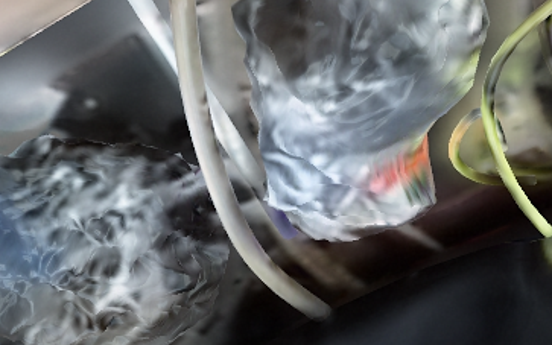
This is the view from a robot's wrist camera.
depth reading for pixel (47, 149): 0.402 meters.
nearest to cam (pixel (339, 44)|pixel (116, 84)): Pixel (339, 44).
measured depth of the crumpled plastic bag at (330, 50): 0.348 meters.
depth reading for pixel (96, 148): 0.401 meters.
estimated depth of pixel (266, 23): 0.358 meters.
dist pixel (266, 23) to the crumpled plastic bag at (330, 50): 0.020 meters.
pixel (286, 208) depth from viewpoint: 0.394 meters.
